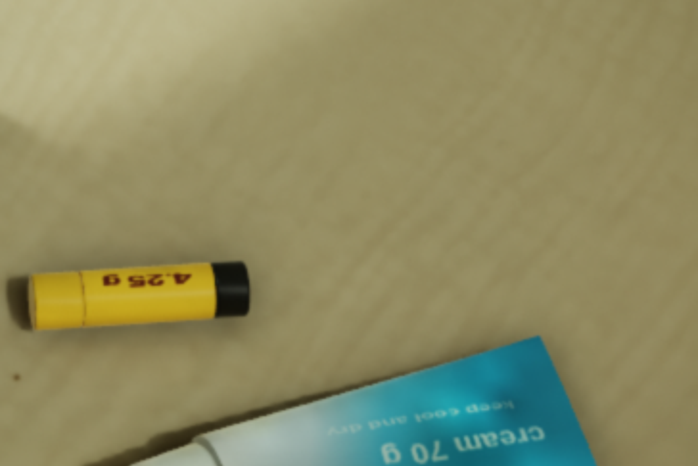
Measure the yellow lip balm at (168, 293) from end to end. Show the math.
True size ≈ 4.7 cm
Endpoints: (84, 299), (249, 288)
Size in pixels = sqrt((249 - 84)^2 + (299 - 288)^2) = 165 px
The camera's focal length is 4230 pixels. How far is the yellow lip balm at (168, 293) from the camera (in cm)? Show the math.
Distance from the camera = focal length * true size / size in pixels = 4230 * 4.7 / 165 = 120.5 cm
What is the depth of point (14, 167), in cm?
122.2
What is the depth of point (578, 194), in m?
1.237
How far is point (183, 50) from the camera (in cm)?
124.6
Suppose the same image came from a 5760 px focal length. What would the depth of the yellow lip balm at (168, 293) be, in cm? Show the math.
Distance from the camera = focal length * true size / size in pixels = 5760 * 4.7 / 165 = 164.1 cm
